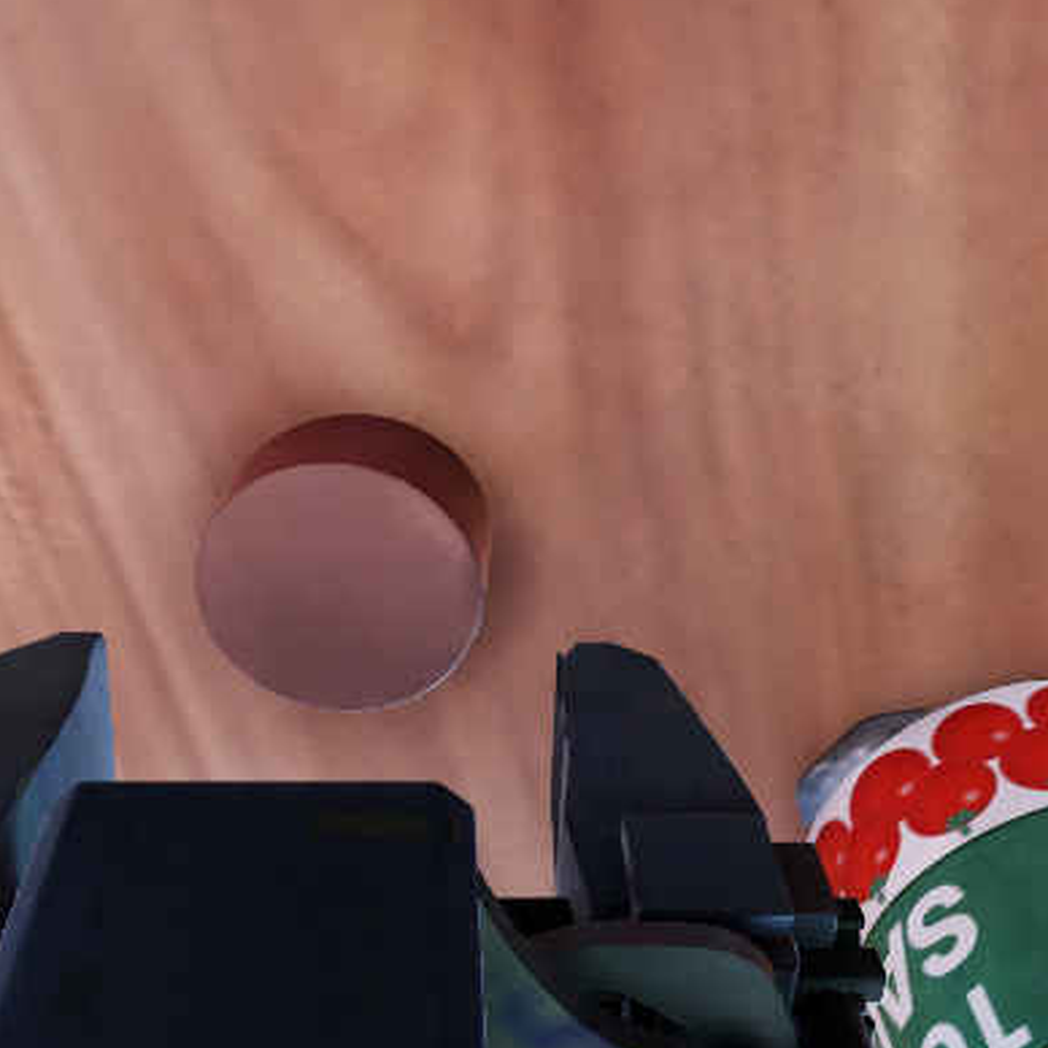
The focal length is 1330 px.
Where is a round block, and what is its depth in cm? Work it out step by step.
Location: (333, 614)
Endpoints: (283, 696), (417, 427)
Size in the image = √((417 − 283)² + (696 − 427)²) = 301 px
Real size ≈ 4.5 cm
Distance from the camera = focal length × real size ÷ size in the image = 1330 × 4.5 ÷ 301 = 19.9 cm
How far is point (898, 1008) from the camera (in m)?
0.190
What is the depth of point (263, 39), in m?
0.167
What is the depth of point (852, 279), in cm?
18.4
